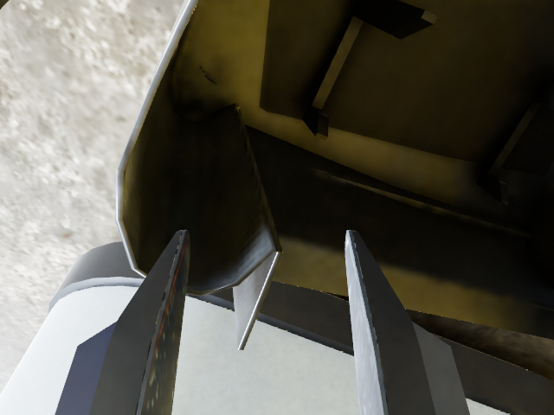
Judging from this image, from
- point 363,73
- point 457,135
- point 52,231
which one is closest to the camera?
point 363,73

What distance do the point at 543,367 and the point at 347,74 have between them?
1.408 ft

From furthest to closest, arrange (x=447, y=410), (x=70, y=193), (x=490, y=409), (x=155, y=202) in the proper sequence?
1. (x=70, y=193)
2. (x=490, y=409)
3. (x=155, y=202)
4. (x=447, y=410)

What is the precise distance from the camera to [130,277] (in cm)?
44.0

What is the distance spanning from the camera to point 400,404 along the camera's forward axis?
2.94 inches

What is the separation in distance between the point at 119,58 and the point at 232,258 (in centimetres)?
26.1

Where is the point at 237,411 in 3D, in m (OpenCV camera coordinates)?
(-0.028, 0.145, 0.383)

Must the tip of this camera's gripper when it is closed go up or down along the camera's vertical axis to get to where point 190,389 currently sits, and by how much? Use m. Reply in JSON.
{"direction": "down", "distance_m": 0.123}

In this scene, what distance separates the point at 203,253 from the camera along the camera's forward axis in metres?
0.188

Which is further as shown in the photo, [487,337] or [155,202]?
[487,337]

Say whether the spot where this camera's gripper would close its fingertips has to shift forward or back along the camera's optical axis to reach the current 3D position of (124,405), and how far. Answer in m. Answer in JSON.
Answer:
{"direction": "back", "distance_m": 0.040}

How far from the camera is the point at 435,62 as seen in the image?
280 mm

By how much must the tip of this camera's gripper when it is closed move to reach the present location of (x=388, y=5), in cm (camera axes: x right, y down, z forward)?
(4.9, -9.1, 11.0)

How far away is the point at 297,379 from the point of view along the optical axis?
1.345ft

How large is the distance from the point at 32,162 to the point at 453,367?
49.8 centimetres

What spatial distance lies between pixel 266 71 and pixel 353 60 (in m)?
0.045

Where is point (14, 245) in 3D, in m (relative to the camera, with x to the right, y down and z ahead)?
(-0.306, 0.045, 0.626)

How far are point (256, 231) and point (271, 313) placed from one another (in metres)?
0.267

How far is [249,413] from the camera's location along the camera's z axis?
0.384 m

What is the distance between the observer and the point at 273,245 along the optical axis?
0.548 feet

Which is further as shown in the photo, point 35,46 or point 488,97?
point 35,46

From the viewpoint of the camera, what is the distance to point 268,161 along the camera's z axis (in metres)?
0.272

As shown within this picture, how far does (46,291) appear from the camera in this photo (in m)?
0.692

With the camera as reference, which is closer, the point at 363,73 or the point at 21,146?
the point at 363,73

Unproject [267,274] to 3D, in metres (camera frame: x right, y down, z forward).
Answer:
(-0.003, 0.021, 0.170)

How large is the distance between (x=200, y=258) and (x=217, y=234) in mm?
13

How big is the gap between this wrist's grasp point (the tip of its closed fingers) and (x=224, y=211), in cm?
9.5
